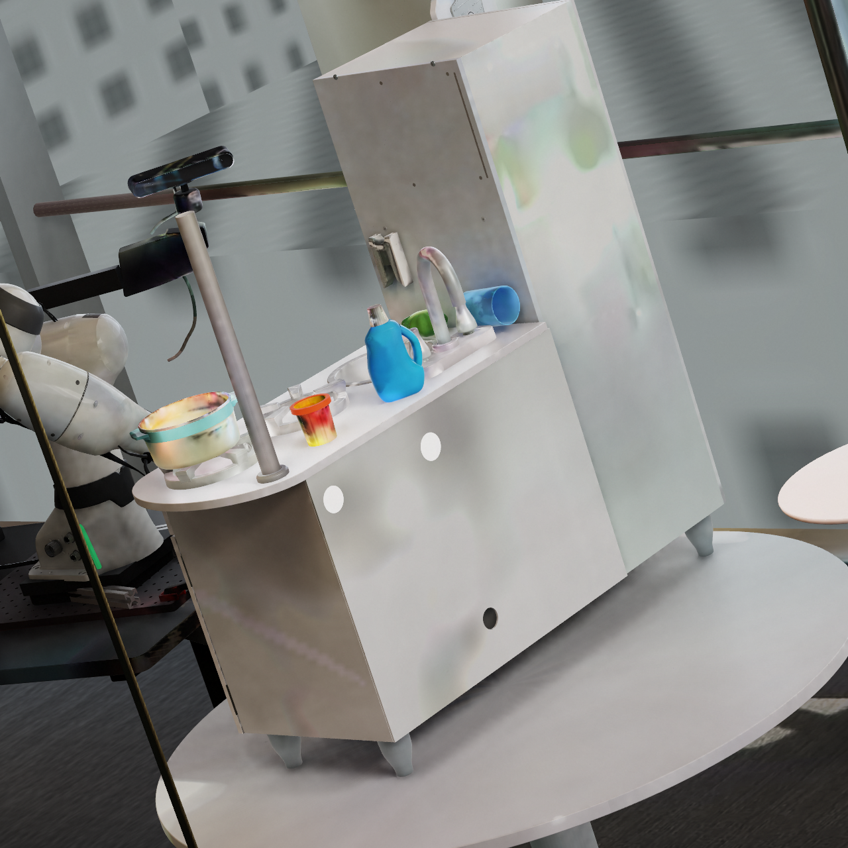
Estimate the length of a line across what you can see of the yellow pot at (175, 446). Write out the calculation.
True size ~ 11.9 cm
Edges: (147, 446), (235, 416)
Size in the image = sqrt((235 - 147)**2 + (446 - 416)**2) = 93 px
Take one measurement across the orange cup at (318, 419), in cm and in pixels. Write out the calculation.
True size ~ 4.3 cm
Edges: (300, 425), (331, 415)
Size in the image = sqrt((331 - 300)**2 + (425 - 415)**2) = 33 px
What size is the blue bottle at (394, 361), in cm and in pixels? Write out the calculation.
True size ~ 10.6 cm
Edges: (389, 319), (399, 399)
Size in the image = sqrt((399 - 389)**2 + (399 - 319)**2) = 81 px
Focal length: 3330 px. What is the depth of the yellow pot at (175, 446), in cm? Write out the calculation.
Depth = focal length * true size / size in the image = 3330 * 11.9 / 93 = 426.1 cm
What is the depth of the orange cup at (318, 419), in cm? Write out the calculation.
Depth = focal length * true size / size in the image = 3330 * 4.3 / 33 = 433.9 cm
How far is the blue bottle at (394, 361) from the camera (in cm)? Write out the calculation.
Depth = focal length * true size / size in the image = 3330 * 10.6 / 81 = 435.8 cm
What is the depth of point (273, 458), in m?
4.185
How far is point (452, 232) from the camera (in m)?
4.552
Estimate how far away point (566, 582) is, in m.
4.523
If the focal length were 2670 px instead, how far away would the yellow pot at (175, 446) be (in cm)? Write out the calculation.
Depth = focal length * true size / size in the image = 2670 * 11.9 / 93 = 341.6 cm
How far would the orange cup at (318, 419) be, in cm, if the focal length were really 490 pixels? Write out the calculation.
Depth = focal length * true size / size in the image = 490 * 4.3 / 33 = 63.8 cm
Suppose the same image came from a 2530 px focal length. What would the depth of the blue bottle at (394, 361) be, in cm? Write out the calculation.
Depth = focal length * true size / size in the image = 2530 * 10.6 / 81 = 331.1 cm
